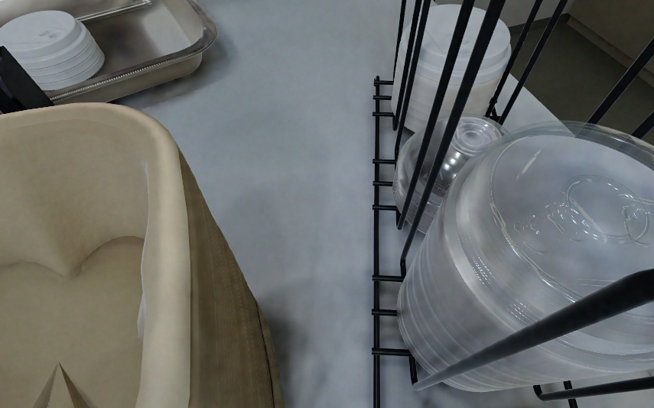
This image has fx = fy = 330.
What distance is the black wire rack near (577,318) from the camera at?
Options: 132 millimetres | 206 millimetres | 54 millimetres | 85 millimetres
54 millimetres
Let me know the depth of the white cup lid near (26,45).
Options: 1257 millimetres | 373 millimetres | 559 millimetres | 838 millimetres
373 millimetres
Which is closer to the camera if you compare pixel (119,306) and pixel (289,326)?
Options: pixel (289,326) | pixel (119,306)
pixel (119,306)
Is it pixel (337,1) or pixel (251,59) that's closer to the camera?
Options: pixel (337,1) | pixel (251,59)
pixel (251,59)
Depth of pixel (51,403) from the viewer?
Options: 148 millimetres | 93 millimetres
93 millimetres
